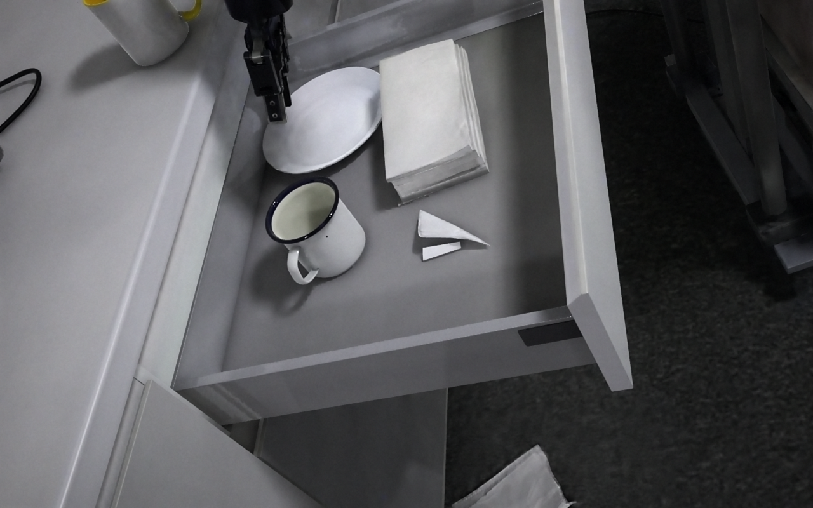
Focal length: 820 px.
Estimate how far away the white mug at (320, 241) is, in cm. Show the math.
Real size ≈ 11.6 cm
Opposite edges: (289, 185), (339, 274)
Size in the image = √((339 - 289)² + (274 - 185)²) = 102 px
Depth = focal length × real size / size in the image = 820 × 11.6 / 102 = 93.3 cm
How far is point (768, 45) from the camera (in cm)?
136.5
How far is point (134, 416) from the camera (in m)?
0.762
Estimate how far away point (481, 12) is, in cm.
107.4
